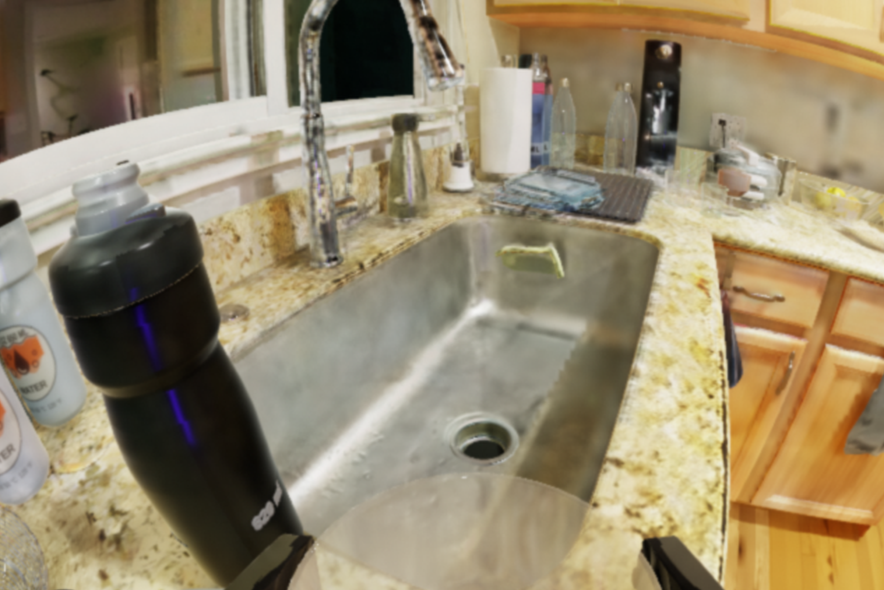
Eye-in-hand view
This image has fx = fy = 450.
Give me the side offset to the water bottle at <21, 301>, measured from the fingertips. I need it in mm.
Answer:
Left by 405 mm
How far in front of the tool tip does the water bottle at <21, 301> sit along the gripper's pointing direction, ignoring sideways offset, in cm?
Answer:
14.6 cm
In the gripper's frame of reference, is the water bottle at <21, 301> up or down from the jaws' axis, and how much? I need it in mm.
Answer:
Up by 79 mm
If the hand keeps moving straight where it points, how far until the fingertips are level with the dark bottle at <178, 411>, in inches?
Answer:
1.8 in
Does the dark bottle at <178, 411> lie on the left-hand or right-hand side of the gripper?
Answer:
Left
